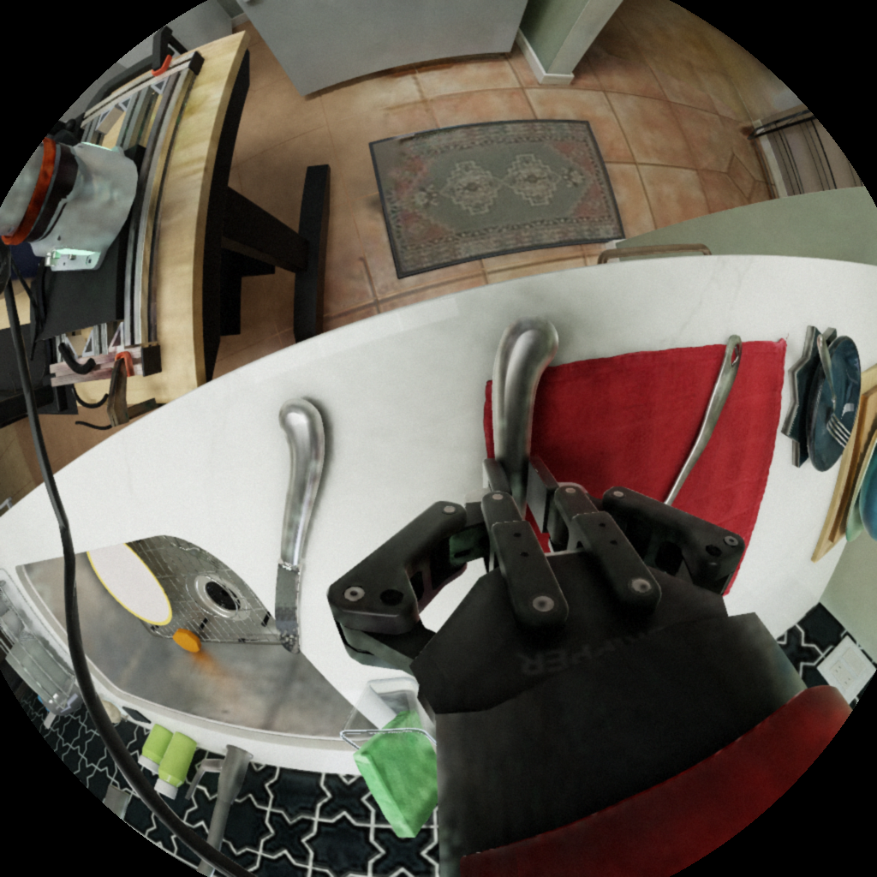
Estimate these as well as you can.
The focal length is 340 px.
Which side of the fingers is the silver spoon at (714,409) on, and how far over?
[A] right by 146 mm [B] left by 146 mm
A

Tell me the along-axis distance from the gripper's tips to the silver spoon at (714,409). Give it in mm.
16 mm

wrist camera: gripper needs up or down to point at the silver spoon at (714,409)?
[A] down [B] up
B

